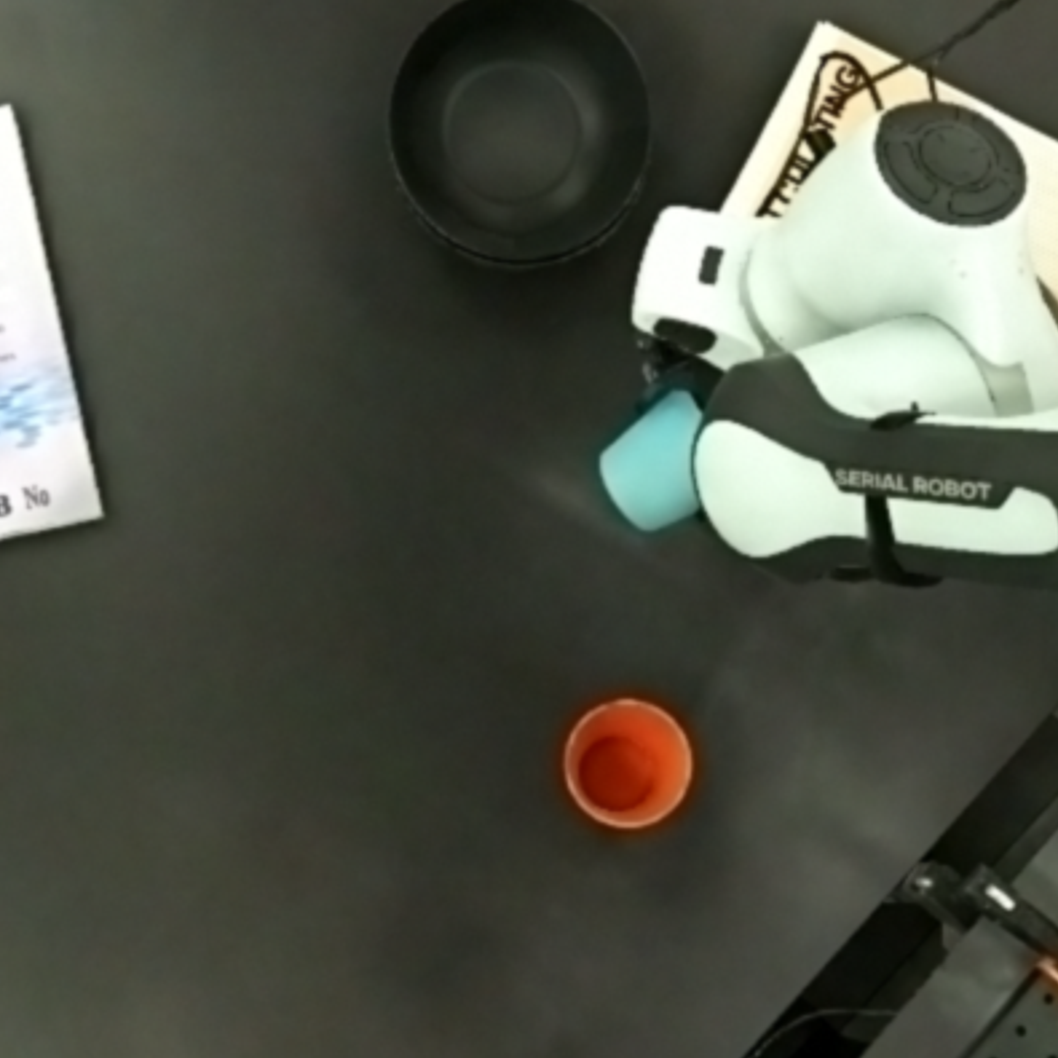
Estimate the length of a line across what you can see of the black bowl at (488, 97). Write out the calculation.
True span ≈ 17.1 cm
Edges: (386, 121), (653, 121)
Apparent span = 653 - 386 = 267 px
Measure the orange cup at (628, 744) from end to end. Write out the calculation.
True span ≈ 7.9 cm
Edges: (628, 699), (628, 827)
Apparent span = 827 - 699 = 128 px
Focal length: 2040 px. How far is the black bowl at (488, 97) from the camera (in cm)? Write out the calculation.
Distance = focal length × true span / apparent span = 2040 × 17.1 / 267 = 130.7 cm
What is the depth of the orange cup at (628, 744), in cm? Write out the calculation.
Distance = focal length × true span / apparent span = 2040 × 7.9 / 128 = 125.9 cm
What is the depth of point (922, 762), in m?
1.34
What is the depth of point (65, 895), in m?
1.31
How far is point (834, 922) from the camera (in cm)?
132.4
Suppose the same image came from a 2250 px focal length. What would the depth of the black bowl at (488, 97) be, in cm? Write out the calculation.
Distance = focal length × true span / apparent span = 2250 × 17.1 / 267 = 144.1 cm
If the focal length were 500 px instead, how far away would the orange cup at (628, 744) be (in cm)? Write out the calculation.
Distance = focal length × true span / apparent span = 500 × 7.9 / 128 = 30.9 cm
